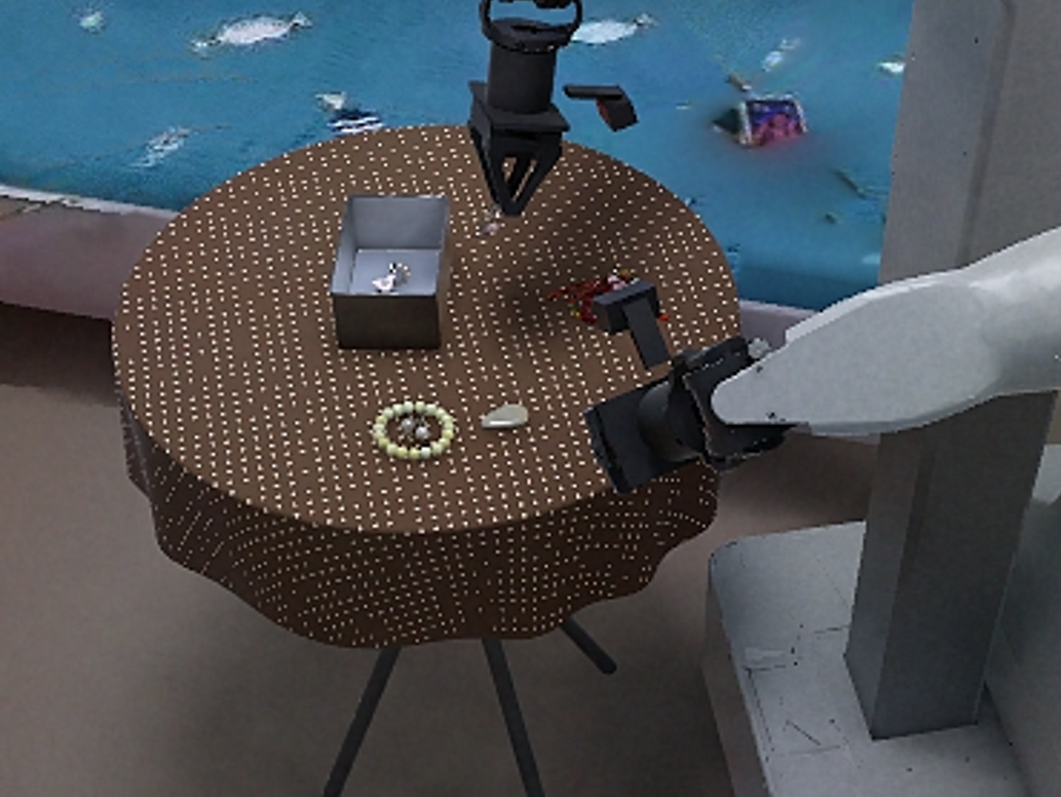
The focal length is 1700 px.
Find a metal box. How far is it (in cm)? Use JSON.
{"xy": [428, 233], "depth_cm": 166.7}
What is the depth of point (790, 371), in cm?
106.9
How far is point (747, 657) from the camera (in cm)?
192.4
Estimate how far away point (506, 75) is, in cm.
142.9
